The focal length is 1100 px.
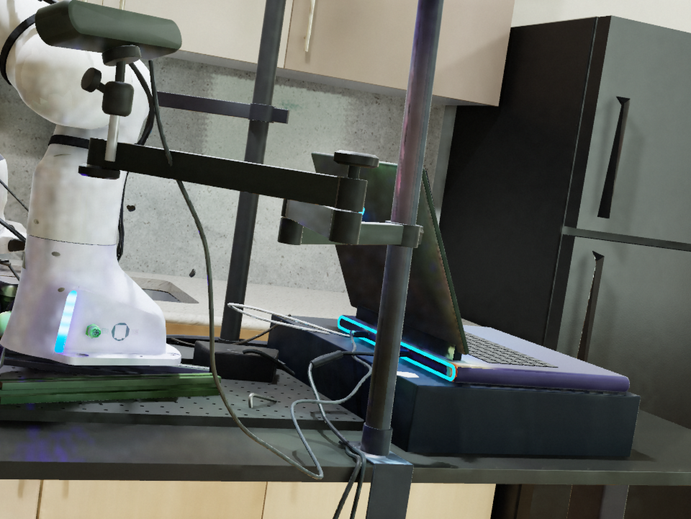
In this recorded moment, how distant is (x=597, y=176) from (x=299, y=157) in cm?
89.4

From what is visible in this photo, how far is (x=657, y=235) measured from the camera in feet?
8.827

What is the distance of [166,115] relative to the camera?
9.727 feet

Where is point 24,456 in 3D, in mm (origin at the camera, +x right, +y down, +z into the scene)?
(-324, 199, 1111)

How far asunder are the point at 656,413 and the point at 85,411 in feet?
6.068

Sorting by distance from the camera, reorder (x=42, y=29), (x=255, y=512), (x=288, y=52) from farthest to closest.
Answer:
(x=288, y=52), (x=255, y=512), (x=42, y=29)

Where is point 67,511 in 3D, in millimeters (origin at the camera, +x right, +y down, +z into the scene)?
(-603, 545, 2381)

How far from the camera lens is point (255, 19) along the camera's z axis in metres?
2.691

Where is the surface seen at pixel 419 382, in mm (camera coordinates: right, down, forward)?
(93, 152, 1367)

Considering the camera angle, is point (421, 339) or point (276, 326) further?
point (276, 326)

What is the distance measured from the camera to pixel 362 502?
8.656 feet

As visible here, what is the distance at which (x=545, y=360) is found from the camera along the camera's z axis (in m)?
1.545

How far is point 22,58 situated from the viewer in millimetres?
1249

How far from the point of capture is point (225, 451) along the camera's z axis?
1239mm

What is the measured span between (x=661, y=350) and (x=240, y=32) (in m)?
1.303

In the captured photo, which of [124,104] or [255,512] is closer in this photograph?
[124,104]

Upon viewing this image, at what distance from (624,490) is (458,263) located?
1.417m

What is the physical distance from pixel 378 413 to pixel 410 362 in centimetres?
21.5

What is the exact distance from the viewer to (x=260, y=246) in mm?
3110

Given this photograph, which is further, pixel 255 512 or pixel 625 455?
pixel 255 512

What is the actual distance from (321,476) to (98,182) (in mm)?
459

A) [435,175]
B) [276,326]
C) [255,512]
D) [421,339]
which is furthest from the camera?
[435,175]

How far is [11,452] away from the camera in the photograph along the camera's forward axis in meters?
1.119
